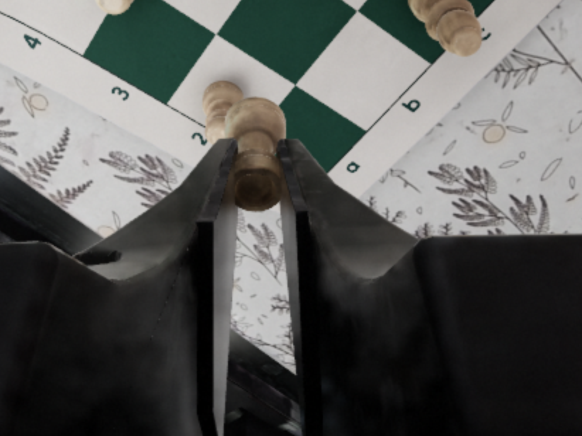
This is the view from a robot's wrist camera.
<question>Is pixel (468, 156) more in the foreground than pixel (257, 354)?</question>
<answer>Yes.</answer>
<question>Checking: how far is pixel (374, 43) from my camera right now? Give it in mm.</question>
<answer>213 mm.</answer>
<question>Is pixel (200, 139) in excess of 100 mm from the lens?</question>
<answer>Yes.</answer>
<question>Depth to pixel (252, 422), please. Give it in mm.</question>
<answer>375 mm.</answer>
<question>How far does the camera sit from pixel (494, 157)? Give it in mm.</question>
<answer>255 mm.</answer>
<question>At what distance from the camera does pixel (149, 194) appear? Give it in mm.</question>
<answer>259 mm.</answer>
<question>Q: distance between pixel (468, 156) and pixel (149, 194)? Give it in mm.</question>
<answer>141 mm.</answer>
